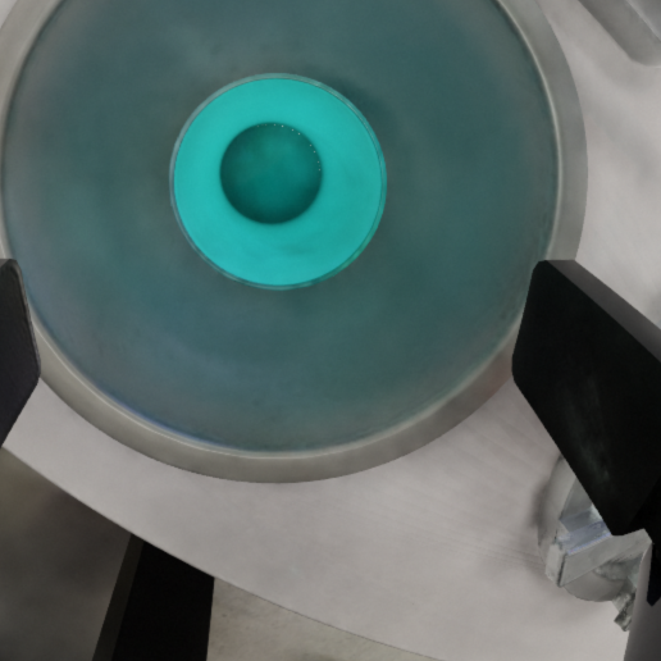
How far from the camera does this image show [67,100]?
0.385 feet

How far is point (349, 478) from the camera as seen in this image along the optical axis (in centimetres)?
14.4

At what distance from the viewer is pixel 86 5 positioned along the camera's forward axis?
0.098 meters

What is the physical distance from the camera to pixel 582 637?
0.664ft

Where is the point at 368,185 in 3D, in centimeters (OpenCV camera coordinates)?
(1.0, -3.5, 11.9)

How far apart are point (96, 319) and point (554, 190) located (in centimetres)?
13.2

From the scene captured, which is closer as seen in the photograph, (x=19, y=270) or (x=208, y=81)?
(x=19, y=270)

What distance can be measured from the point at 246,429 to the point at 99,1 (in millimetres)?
124

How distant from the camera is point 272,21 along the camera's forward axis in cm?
13.8

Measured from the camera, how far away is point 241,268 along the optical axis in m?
0.119

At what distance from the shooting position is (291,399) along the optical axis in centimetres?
15.4

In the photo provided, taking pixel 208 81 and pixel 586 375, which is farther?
pixel 208 81

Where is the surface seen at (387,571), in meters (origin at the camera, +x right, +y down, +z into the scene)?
(0.021, 0.082, 0.160)

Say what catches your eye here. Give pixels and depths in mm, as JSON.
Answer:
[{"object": "turquoise cup", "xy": [254, 167], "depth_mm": 165}]

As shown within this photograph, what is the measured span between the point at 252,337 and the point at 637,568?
0.624 feet

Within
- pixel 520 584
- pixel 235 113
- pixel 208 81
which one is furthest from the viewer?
pixel 520 584

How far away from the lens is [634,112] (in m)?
0.121

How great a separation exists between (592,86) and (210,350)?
14.0cm
